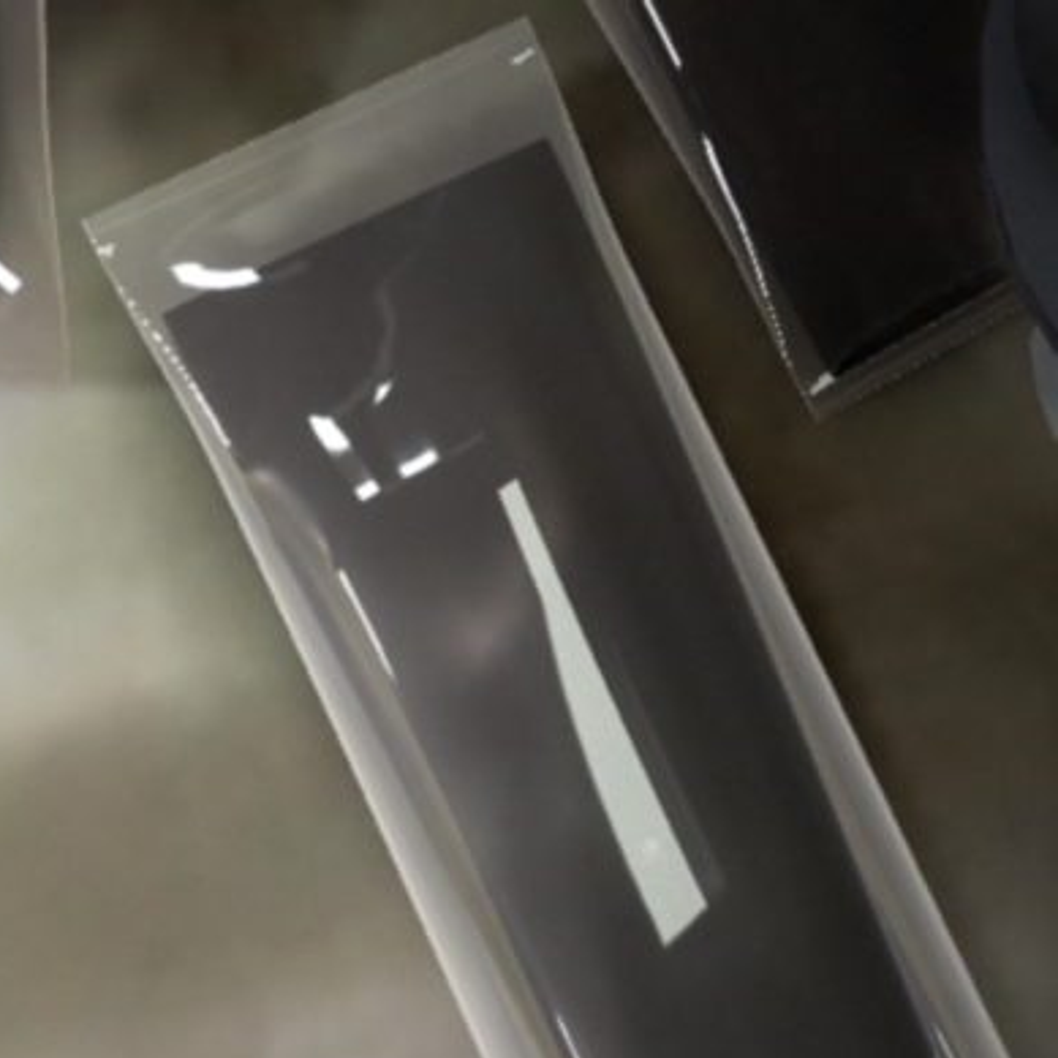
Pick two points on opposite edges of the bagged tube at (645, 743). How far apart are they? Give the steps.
Real size ~ 5.3 cm
Opposite edges: (394, 858), (820, 663)
Size in pixels = sqrt((820 - 394)**2 + (858 - 663)**2) = 469 px
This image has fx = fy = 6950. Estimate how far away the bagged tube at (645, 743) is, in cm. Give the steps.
Distance from the camera = focal length * real size / size in pixels = 6950 * 5.3 / 469 = 78.5 cm
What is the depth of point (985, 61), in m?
0.56
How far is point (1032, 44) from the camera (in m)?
0.55
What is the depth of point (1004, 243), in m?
0.56
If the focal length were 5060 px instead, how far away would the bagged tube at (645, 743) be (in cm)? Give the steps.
Distance from the camera = focal length * real size / size in pixels = 5060 * 5.3 / 469 = 57.2 cm
